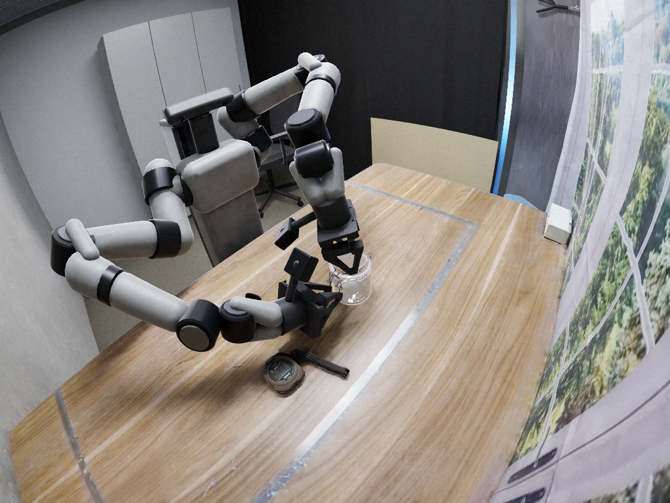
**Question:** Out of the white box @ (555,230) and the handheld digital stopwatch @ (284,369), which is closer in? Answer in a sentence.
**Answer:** Of the white box @ (555,230) and the handheld digital stopwatch @ (284,369), nearest the camera position is the handheld digital stopwatch.

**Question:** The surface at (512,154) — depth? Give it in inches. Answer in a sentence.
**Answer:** From where the picture was taken, the surface at (512,154) is about 69 inches away.

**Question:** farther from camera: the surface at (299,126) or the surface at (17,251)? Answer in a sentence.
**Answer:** Out of the surface at (299,126) and the surface at (17,251), the one further from the camera is the surface at (17,251).

